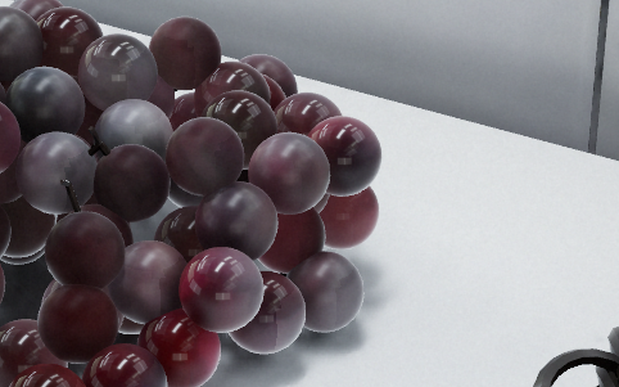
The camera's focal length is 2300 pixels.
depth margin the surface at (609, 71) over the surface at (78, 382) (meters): 0.153
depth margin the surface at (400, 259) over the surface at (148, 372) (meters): 0.079
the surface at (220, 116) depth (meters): 0.545
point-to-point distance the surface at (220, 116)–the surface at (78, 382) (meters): 0.079
